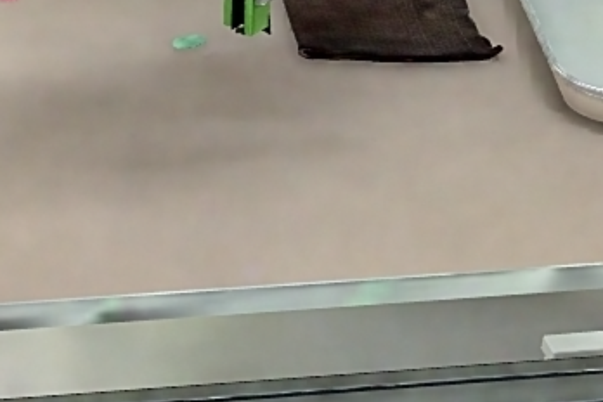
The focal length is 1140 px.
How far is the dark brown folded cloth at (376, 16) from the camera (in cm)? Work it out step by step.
Real size ≈ 15.5 cm
Edges: (287, 16), (469, 16)
Size in pixels = 469 − 287 = 182 px
Distance from the camera = focal length × real size / size in pixels = 1140 × 15.5 / 182 = 97.1 cm
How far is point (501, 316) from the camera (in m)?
2.000
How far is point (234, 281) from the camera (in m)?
0.639
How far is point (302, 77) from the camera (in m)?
0.867
